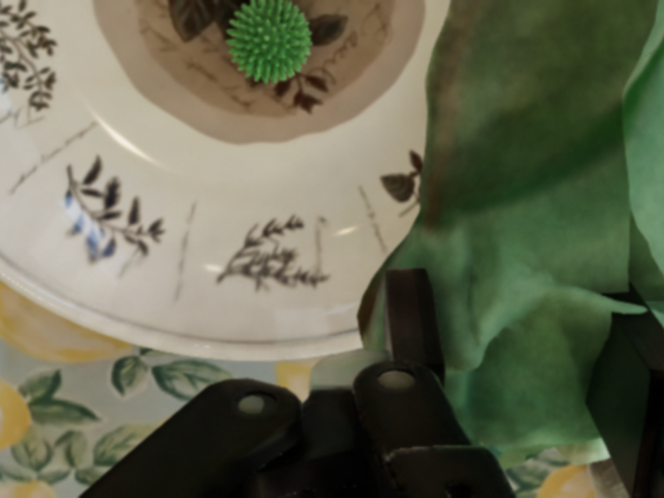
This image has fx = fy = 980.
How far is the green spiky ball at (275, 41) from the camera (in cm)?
43.8
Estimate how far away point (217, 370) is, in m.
0.612
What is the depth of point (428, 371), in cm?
12.9
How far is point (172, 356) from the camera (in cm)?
60.1
